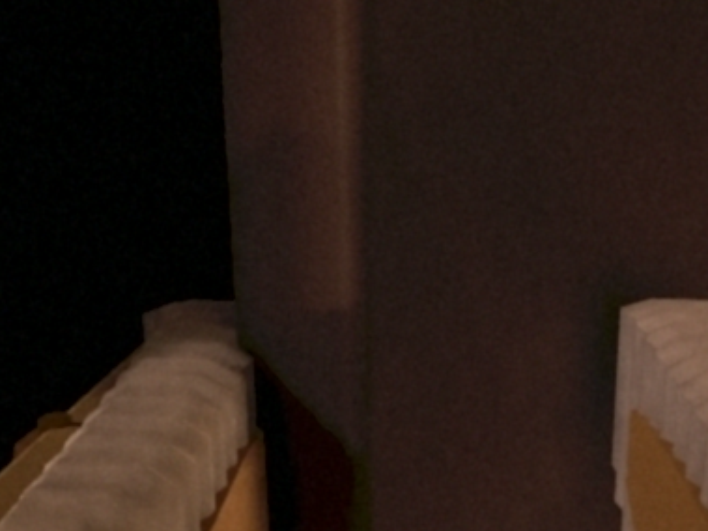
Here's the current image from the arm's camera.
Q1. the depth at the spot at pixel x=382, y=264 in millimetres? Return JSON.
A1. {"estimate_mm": 127}

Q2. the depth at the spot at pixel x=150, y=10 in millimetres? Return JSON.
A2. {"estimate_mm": 323}

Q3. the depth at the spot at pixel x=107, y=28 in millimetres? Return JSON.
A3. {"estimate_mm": 337}

